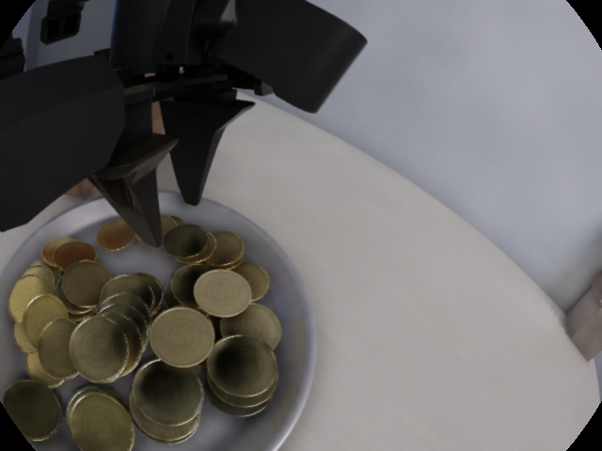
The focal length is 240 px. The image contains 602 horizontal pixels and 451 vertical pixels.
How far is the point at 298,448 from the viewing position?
0.254 feet

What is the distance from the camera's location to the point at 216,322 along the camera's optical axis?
0.117 metres

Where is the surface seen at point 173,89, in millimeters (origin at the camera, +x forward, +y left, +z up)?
(90, 60, 64)

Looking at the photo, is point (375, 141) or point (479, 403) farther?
point (375, 141)

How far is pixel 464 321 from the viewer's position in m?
0.170

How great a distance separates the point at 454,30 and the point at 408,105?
0.193 meters

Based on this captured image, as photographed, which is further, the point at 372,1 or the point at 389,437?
the point at 372,1

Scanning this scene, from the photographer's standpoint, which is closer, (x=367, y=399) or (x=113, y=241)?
(x=367, y=399)

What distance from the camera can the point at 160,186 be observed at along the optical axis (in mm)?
204

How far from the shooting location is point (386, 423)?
9.4 cm

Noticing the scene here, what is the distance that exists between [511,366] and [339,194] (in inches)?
10.89

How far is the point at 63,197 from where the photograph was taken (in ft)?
0.481

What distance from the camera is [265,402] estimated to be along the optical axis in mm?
87

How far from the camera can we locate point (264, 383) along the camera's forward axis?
0.092m

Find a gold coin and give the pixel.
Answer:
(166, 400)

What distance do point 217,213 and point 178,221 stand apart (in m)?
0.032

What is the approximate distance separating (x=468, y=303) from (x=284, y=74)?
0.250 metres

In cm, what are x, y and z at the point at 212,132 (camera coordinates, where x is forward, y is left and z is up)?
(12.7, 5.2, 5.5)
